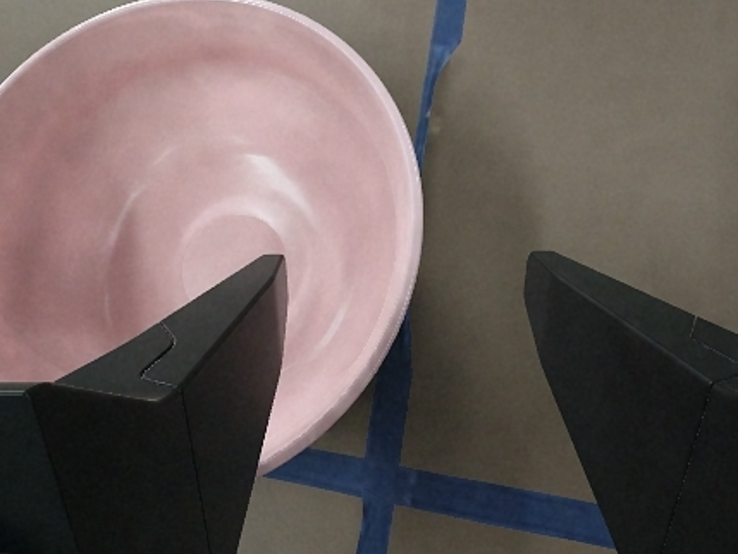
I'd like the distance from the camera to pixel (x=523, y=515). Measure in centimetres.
It's 16.7 centimetres away.
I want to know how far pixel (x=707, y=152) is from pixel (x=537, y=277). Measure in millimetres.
Looks like 109 millimetres.
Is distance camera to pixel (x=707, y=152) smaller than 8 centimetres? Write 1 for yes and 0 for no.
0
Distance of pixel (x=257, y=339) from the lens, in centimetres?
Its depth is about 8.9 centimetres.
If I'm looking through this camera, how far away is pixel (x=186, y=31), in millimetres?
The camera is 152 millimetres from pixel (x=186, y=31).
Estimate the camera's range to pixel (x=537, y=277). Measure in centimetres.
About 10.6 centimetres from the camera.
